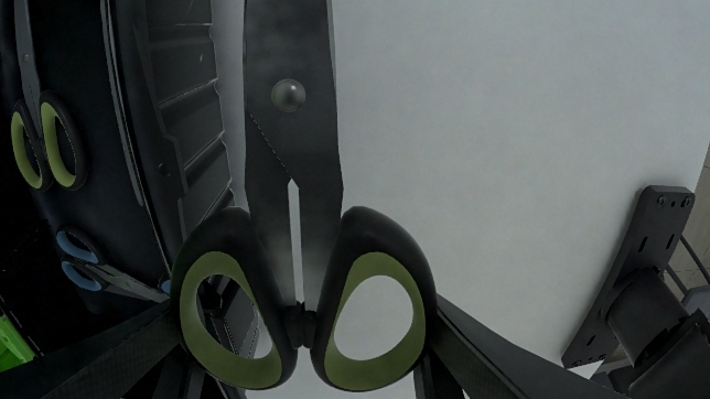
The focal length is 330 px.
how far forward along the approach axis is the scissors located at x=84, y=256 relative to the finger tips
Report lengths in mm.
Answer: around 111 mm
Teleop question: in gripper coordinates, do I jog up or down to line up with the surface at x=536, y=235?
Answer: down
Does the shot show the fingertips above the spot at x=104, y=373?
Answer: yep
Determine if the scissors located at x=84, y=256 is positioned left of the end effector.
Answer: yep
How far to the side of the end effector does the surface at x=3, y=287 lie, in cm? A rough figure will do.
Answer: left: 24 cm
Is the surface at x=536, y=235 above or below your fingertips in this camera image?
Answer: above
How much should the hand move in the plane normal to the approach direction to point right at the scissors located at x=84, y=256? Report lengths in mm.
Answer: left: 186 mm, down: 59 mm
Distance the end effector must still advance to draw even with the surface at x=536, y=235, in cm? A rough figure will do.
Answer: around 10 cm
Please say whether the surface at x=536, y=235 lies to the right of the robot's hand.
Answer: yep
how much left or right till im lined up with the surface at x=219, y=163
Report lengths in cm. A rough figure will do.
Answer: left: 5 cm
